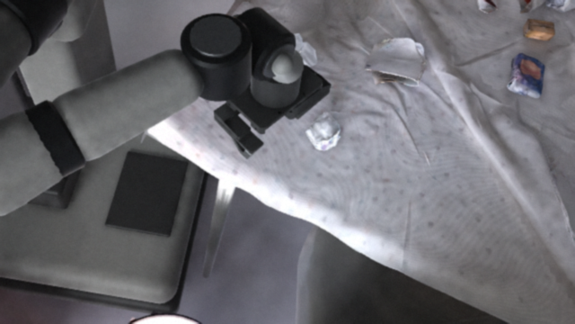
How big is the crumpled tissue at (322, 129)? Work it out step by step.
True size ≈ 5.1 cm
Edges: (313, 119), (336, 145)
Apparent size = √((336 - 313)² + (145 - 119)²) = 35 px
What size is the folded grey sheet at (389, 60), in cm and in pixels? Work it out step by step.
True size ≈ 9.6 cm
Edges: (367, 59), (426, 62)
Apparent size = √((426 - 367)² + (62 - 59)²) = 59 px
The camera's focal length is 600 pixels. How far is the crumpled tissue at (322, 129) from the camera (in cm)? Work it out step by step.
Depth = focal length · true size / apparent size = 600 · 5.1 / 35 = 87.4 cm
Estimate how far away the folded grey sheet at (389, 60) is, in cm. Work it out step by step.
Depth = focal length · true size / apparent size = 600 · 9.6 / 59 = 97.6 cm
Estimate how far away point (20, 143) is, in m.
0.466
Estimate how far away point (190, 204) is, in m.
1.419
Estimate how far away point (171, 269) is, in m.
1.328
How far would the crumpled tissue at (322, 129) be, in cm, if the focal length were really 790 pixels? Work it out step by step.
Depth = focal length · true size / apparent size = 790 · 5.1 / 35 = 115.1 cm
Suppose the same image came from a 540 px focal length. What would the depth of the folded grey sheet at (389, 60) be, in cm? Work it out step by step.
Depth = focal length · true size / apparent size = 540 · 9.6 / 59 = 87.9 cm
